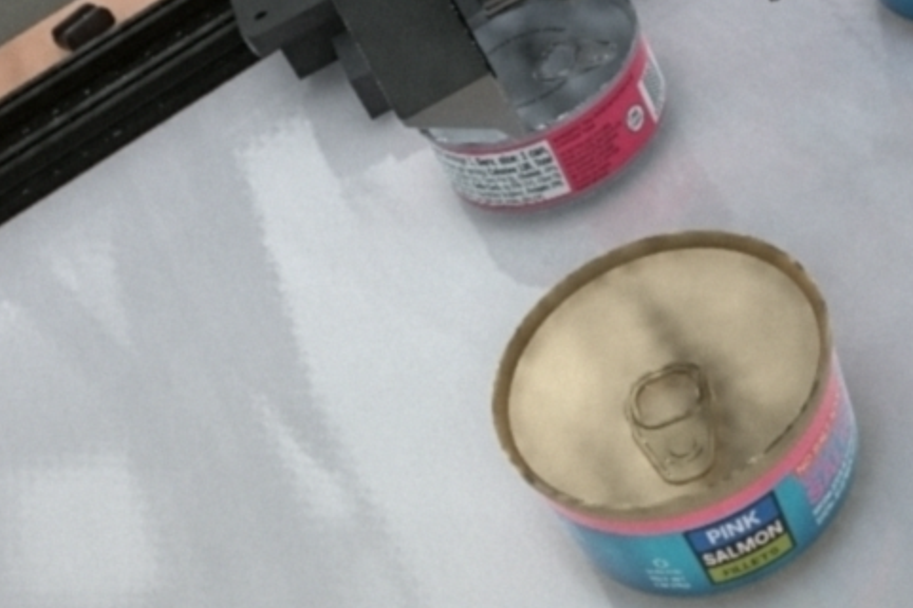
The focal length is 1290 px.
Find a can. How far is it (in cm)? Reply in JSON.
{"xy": [621, 113], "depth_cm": 42.2}
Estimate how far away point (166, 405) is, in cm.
44.0
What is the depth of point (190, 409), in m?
0.434
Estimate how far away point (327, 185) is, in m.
0.496
